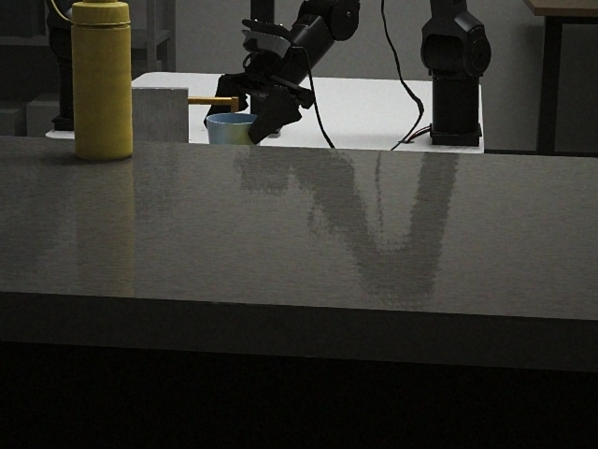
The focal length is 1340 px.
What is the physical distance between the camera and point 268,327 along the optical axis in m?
0.958

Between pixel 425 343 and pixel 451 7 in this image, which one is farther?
pixel 451 7

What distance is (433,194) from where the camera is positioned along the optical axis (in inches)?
51.00

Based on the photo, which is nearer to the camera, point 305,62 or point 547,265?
point 547,265

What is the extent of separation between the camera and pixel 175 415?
1005mm

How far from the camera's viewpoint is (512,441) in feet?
3.218

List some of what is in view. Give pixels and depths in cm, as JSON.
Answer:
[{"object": "yellow squeeze bottle", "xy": [94, 108], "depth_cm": 140.5}]

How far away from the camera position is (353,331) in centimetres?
95.2

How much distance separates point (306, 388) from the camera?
988mm

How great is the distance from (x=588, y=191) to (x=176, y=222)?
41.9cm

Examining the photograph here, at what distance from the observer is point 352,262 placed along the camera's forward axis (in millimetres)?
1061

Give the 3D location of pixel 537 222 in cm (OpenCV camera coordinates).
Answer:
(21.4, -0.2, 119.5)

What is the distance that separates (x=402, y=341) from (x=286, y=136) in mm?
1185

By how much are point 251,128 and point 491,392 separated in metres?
0.802

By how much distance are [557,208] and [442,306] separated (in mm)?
332

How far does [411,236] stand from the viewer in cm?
114.2

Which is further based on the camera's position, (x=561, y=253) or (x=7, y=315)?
(x=561, y=253)

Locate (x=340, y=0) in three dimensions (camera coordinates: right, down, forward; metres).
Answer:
(0.056, -0.302, 1.803)
